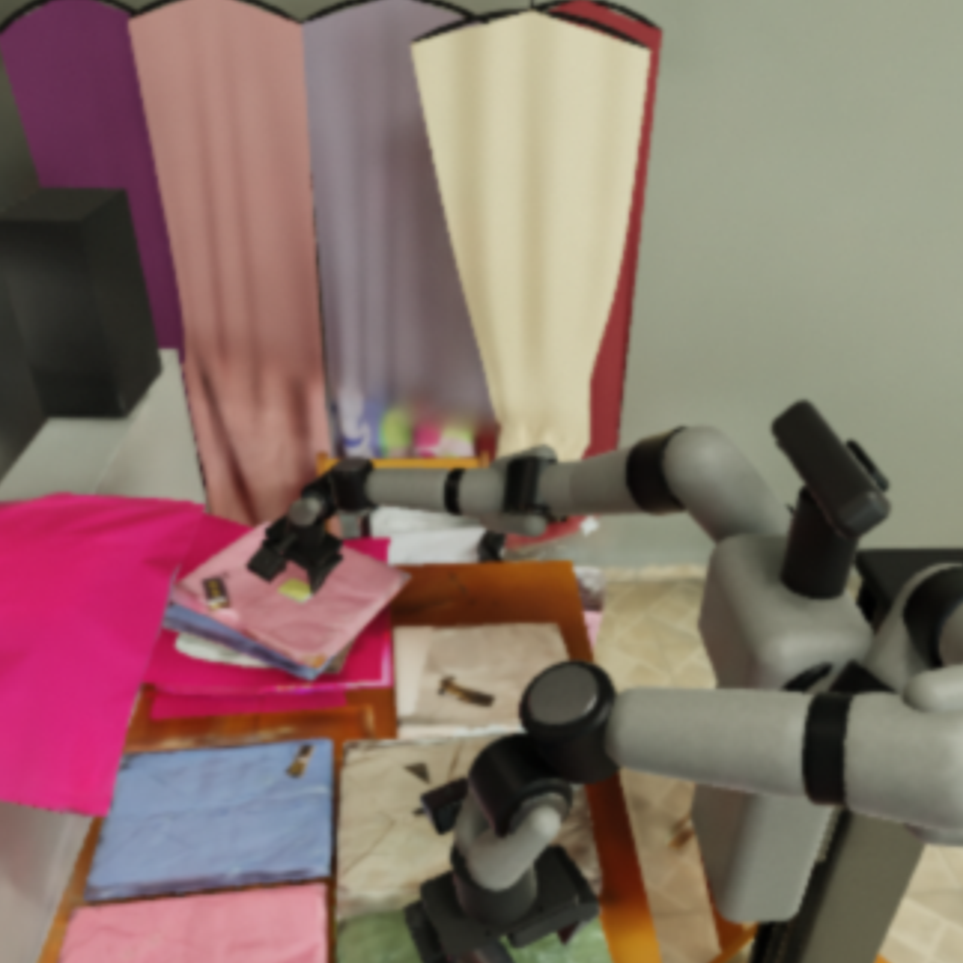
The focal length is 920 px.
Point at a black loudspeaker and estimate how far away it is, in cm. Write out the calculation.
Location: (61, 332)
Edge pixels: (53, 188), (100, 417)
Size in pixels = √((100 - 53)² + (417 - 188)²) = 234 px
Actual size ≈ 33.1 cm
Distance = focal length × actual size / size in pixels = 920 × 33.1 / 234 = 130.1 cm
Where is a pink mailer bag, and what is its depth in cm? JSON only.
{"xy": [183, 675], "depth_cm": 137.6}
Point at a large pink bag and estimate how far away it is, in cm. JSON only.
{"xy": [37, 642], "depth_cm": 93.2}
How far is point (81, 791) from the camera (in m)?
0.828
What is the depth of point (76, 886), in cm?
110.4
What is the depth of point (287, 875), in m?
1.105
